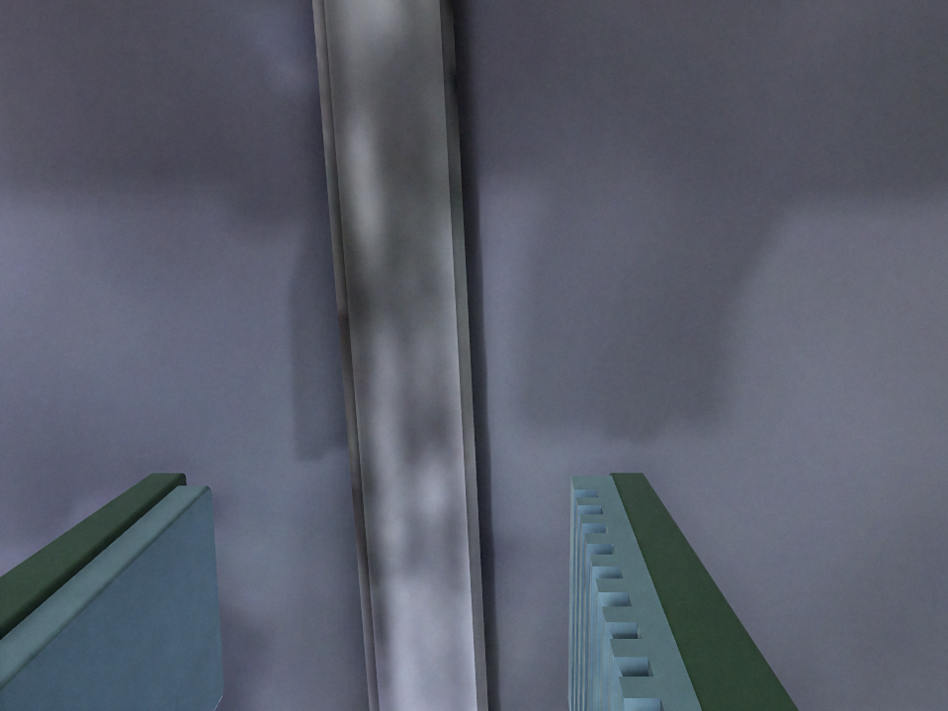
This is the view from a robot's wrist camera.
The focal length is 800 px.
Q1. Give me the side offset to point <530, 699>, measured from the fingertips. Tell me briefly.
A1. For point <530, 699>: 1.4cm to the right.

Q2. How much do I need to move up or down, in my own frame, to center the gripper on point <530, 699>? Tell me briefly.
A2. Approximately 3.5cm down.

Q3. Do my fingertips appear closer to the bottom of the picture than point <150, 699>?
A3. No.

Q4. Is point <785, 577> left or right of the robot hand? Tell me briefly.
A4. Going by the photo, right.

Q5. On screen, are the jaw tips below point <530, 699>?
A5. No.

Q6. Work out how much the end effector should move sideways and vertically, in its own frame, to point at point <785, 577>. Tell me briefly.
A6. Go 5.3cm to the right and 1.7cm down.

